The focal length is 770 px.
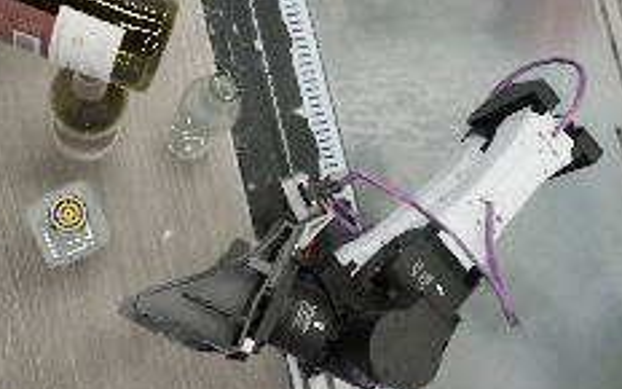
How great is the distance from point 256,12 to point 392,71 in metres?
0.193

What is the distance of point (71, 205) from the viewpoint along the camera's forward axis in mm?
605

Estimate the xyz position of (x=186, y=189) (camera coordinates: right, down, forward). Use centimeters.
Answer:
(-14.9, -0.7, 91.0)

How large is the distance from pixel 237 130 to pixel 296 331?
1.290 ft

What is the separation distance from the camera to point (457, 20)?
1.041m

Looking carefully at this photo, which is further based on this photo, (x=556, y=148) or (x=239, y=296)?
(x=556, y=148)

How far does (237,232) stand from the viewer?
92.3cm

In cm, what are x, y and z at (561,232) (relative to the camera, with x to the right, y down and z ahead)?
(32.9, 4.9, 105.0)

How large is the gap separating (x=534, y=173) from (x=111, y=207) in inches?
18.34

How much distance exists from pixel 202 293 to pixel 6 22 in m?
0.229

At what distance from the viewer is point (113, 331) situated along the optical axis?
867 mm

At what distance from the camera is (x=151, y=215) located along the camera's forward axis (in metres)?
0.894

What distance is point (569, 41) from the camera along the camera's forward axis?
3.574 ft

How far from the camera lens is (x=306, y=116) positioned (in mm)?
960

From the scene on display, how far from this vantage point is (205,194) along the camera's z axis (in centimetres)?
91.6

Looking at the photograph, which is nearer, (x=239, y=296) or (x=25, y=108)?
(x=239, y=296)
